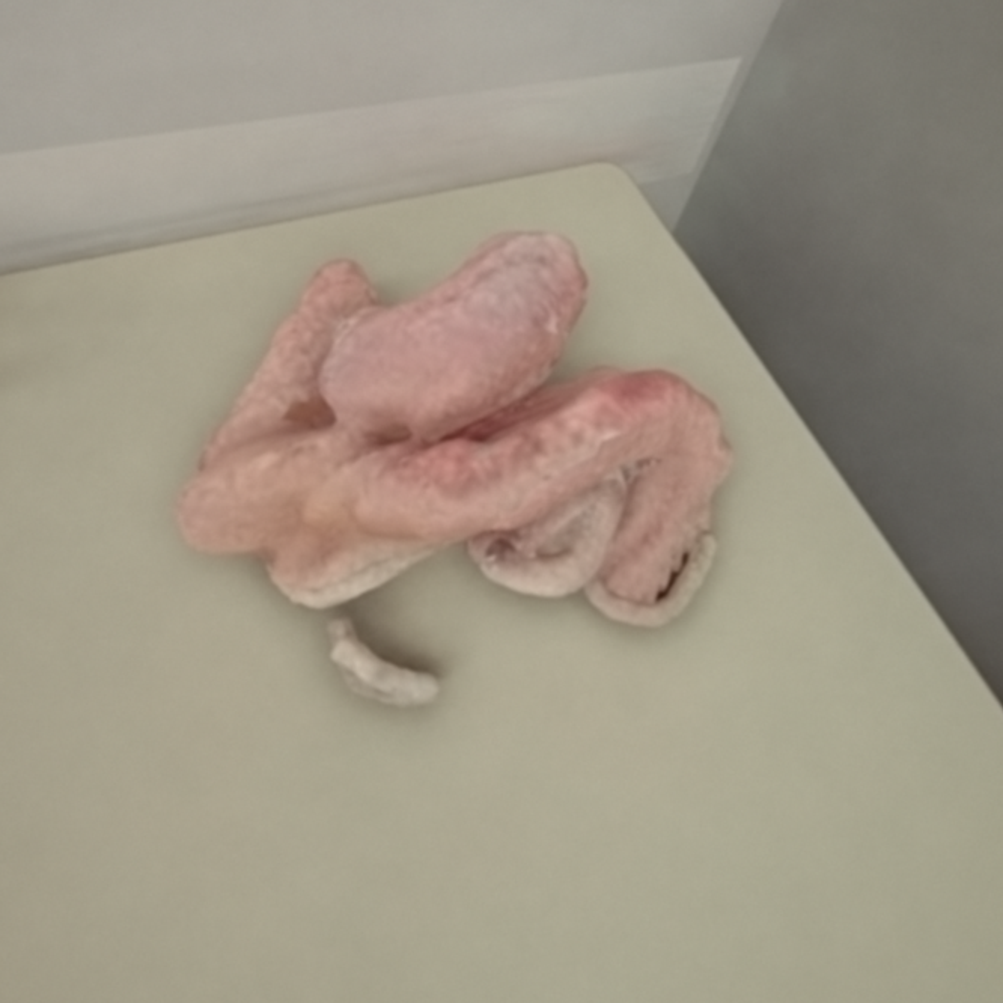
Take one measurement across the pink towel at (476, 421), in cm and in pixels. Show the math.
Physical size ≈ 14.4 cm
Opposite edges: (232, 408), (724, 435)
Size in the image = √((724 − 232)² + (435 − 408)²) = 493 px
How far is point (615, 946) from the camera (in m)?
0.147
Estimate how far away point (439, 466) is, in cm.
13.8
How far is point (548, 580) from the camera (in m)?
0.168
